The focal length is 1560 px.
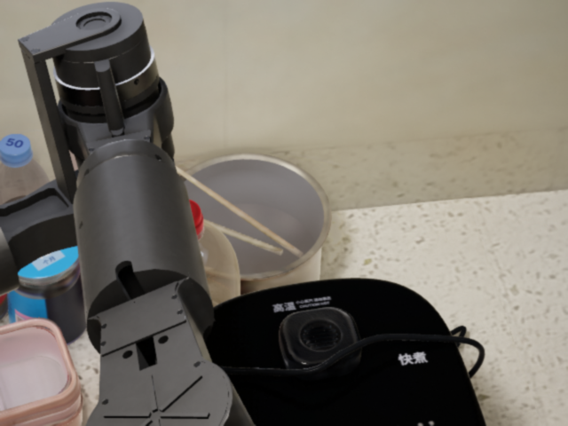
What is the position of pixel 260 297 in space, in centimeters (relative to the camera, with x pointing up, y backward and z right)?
(-7.8, -143.6, -2.2)

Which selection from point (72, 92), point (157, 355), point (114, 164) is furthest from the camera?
point (72, 92)

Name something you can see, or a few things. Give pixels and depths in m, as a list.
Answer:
- black power cord [454, 331]: 1.671 m
- cream chopstick [241, 238]: 1.626 m

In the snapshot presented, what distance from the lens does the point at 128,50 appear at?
1.03 metres

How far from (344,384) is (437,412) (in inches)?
3.30

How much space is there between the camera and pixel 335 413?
4.417ft

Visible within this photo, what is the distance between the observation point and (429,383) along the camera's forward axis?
4.498ft

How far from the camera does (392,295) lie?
1440 mm

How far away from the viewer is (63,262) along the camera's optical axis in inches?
62.56

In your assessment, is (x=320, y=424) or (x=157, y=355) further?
(x=320, y=424)

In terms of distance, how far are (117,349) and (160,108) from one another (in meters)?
0.25

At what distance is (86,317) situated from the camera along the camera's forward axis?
0.89 meters

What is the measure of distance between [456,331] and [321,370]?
0.36 metres

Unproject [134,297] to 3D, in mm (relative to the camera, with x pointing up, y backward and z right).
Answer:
(-49, -906, -87)

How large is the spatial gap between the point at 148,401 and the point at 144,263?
0.10m

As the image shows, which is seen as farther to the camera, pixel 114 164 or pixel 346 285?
pixel 346 285

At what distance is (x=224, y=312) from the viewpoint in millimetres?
1422

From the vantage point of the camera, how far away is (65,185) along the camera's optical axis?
1.08 m
